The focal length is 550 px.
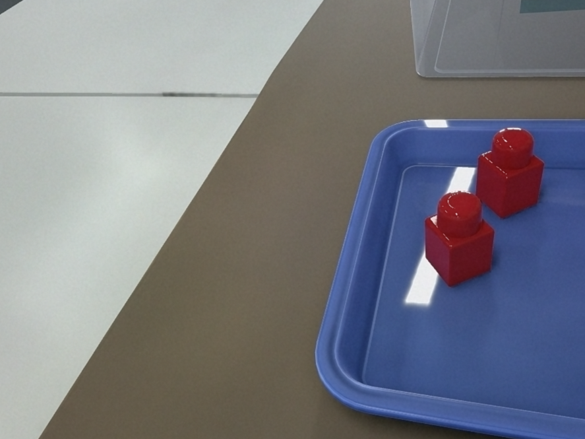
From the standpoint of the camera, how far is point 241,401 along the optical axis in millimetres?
334

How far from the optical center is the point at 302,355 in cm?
35.1

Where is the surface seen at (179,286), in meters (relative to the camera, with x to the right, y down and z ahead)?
(-0.085, 0.051, 0.415)

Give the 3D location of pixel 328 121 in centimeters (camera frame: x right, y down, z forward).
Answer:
(3.5, -9.5, 54.4)

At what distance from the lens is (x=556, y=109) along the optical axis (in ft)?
1.629

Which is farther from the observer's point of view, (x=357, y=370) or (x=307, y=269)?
(x=307, y=269)

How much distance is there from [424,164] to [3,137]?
1.587 feet

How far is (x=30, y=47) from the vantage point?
0.837 meters

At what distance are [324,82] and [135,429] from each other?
40.3 cm

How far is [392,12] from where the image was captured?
71.0 cm

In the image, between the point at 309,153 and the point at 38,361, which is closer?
the point at 38,361

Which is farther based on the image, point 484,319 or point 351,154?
point 351,154

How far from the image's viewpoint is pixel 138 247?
46.0 centimetres

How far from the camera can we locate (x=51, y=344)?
39.8 cm

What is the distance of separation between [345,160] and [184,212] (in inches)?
5.85

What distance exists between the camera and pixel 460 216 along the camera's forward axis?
334 mm

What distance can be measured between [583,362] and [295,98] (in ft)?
1.239
